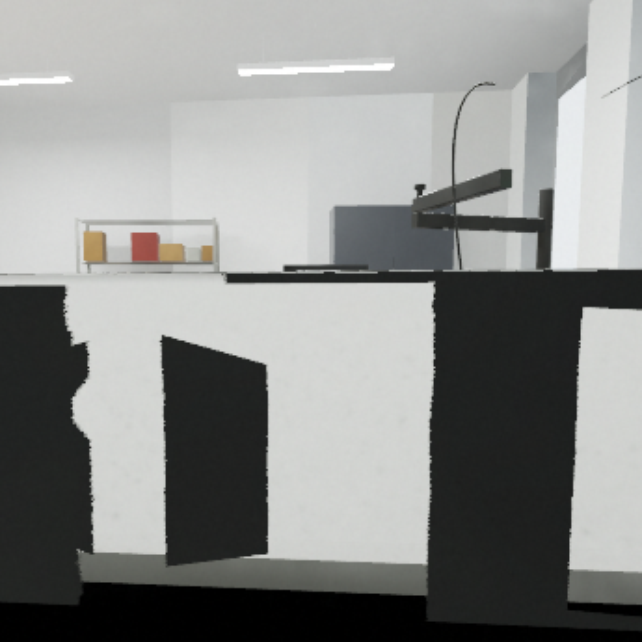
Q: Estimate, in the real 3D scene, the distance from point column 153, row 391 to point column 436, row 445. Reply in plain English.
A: I get 3.8 in.
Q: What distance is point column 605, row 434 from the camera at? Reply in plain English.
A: That's 8.4 in.
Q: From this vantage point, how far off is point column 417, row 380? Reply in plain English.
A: Roughly 8.4 in.
